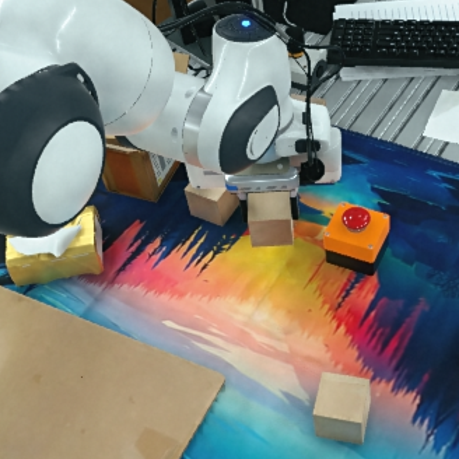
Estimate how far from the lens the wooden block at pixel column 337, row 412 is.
About 96.1 centimetres
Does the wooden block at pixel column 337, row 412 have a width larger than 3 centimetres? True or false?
True
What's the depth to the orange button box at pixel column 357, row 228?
About 111.6 centimetres
